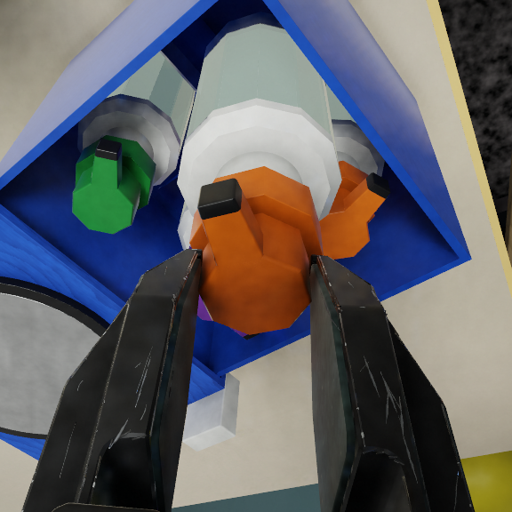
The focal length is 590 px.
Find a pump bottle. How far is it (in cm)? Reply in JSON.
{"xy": [248, 166], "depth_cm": 13.3}
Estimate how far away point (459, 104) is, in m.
0.286
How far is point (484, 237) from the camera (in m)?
0.337
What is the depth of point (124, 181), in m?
0.200
